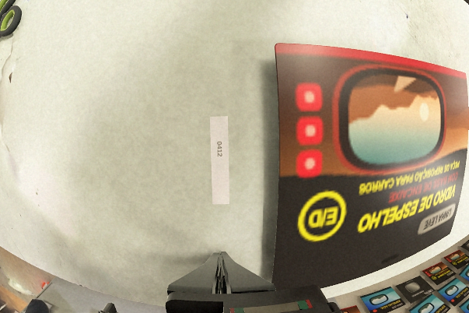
Straight-line range from the fingertips to the surface at (57, 275): 198 mm.
